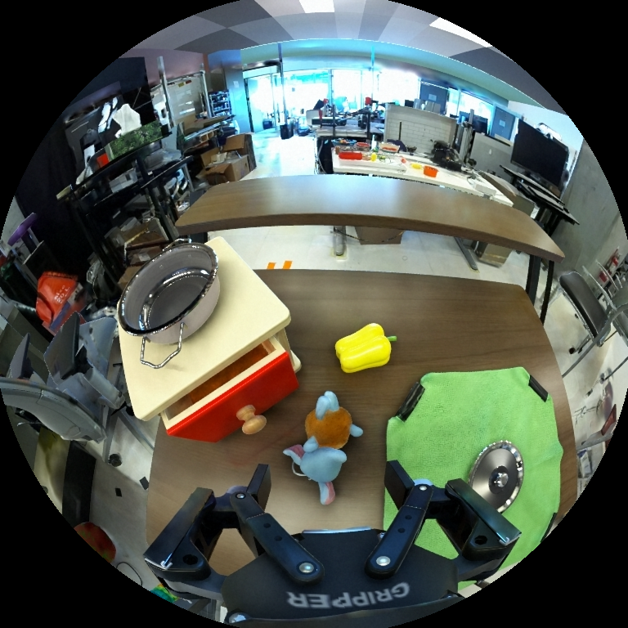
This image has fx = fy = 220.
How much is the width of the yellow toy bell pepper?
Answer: About 4.5 centimeters.
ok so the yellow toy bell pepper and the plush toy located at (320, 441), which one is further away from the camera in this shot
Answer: The yellow toy bell pepper, I'd say.
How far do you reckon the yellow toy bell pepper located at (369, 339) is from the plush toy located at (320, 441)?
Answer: 11.4 centimeters or so.
